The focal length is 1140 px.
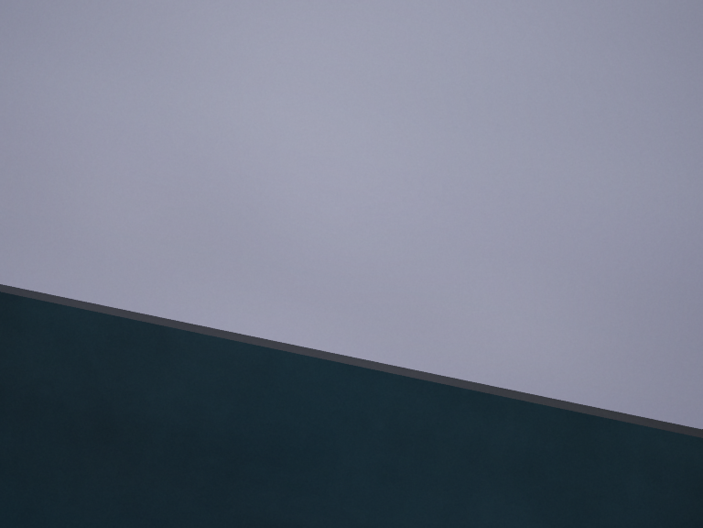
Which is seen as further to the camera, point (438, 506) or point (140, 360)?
point (140, 360)

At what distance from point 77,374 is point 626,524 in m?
0.874

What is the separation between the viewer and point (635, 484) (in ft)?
5.497

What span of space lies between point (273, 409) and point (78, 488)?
313 millimetres

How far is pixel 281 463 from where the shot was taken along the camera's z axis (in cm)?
170.5

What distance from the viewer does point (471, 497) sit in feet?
5.465

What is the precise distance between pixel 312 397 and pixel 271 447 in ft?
0.354

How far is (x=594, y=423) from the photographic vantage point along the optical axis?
68.59 inches

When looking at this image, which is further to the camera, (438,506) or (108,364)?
(108,364)

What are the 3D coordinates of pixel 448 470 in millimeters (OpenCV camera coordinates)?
(145, 308, 1694)

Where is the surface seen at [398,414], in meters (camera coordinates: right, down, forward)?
(0.073, 0.233, 1.756)

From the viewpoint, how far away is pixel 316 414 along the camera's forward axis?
1.758 m

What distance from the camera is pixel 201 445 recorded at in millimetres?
1727

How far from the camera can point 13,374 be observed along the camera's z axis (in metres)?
1.812

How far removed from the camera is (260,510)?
1.657 m

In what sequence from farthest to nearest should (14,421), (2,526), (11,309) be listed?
(11,309)
(14,421)
(2,526)

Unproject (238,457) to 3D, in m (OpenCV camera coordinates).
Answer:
(-0.170, 0.292, 1.712)

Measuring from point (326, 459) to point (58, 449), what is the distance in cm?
40.8

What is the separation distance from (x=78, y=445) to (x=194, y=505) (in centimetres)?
21.1

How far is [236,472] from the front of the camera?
1.696 meters

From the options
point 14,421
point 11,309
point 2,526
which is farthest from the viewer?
point 11,309

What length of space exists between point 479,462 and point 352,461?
18.9 cm
